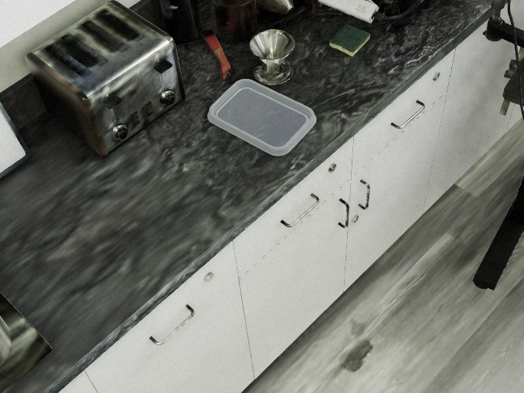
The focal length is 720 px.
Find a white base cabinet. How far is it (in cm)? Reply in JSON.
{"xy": [378, 199], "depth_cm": 202.2}
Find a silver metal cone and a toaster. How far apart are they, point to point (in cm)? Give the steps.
Silver metal cone: at (269, 40), depth ≈ 172.7 cm
Toaster: at (124, 96), depth ≈ 156.7 cm
Difference in the image plane ≈ 36.0 cm
Depth difference = 172.7 - 156.7 = 16.0 cm
Straight-line distance = sqrt(difference in the image plane^2 + depth difference^2) = sqrt(36.0^2 + 16.0^2) = 39.4 cm
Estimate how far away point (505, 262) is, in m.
2.293
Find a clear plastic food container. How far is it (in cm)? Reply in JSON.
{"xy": [250, 121], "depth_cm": 166.5}
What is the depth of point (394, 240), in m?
2.329
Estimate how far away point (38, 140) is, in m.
1.694
